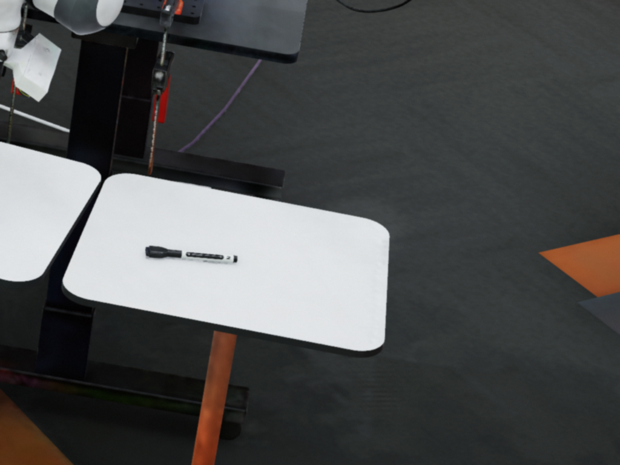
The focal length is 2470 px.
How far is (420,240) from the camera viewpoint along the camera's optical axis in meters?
4.767

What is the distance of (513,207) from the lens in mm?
4951

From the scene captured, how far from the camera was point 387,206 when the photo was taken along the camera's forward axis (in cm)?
486.4

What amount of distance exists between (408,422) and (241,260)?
0.976 metres

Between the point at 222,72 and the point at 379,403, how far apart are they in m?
1.256

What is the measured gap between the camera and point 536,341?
450.4 centimetres

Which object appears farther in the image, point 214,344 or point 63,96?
point 63,96

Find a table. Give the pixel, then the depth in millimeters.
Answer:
(301,269), 3302 millimeters

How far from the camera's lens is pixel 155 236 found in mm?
3313

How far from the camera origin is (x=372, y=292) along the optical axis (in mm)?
3281

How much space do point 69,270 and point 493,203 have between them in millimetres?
1888

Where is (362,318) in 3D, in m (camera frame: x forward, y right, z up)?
(3.217, 0.069, -0.112)

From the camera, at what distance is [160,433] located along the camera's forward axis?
159.00 inches

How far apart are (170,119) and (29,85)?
6.082 ft

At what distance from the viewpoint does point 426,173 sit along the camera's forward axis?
5020 mm

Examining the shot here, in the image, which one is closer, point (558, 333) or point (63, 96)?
point (558, 333)

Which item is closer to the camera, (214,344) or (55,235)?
(55,235)

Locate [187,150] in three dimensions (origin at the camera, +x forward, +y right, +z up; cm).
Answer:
(493.0, -24.5, 16.4)
